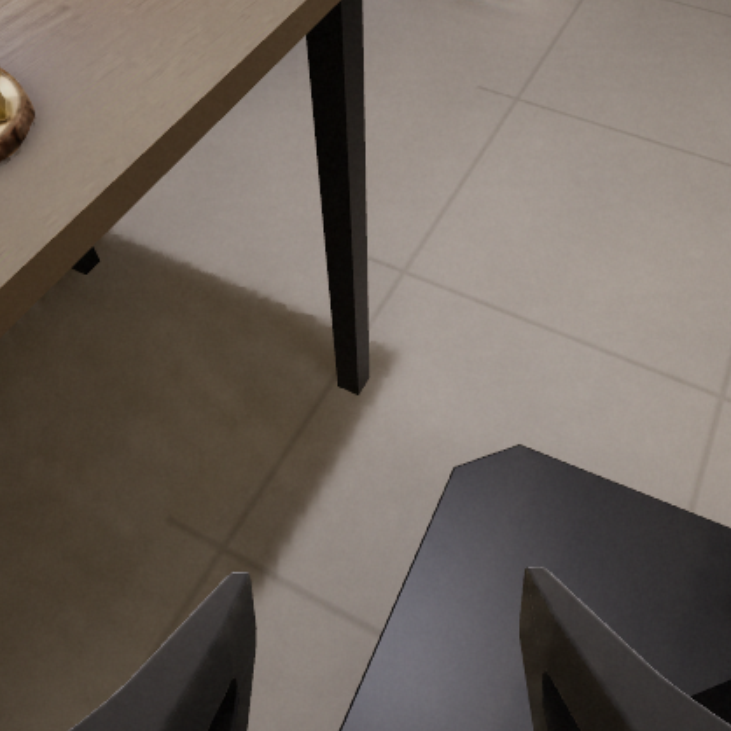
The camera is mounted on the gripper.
[request] Looking at the image, does the spot at pixel 84,163 sit to the right of the end effector?
1: No
2: Yes
[reply] 1
[request] I need to line up with the spot at pixel 63,205. How far sideways?
1: right: 171 mm
2: left: 171 mm
[reply] 2
[request] how far is the spot at pixel 84,163 in front of gripper along the direction its pointing
1: 589 mm
2: 328 mm
[reply] 2
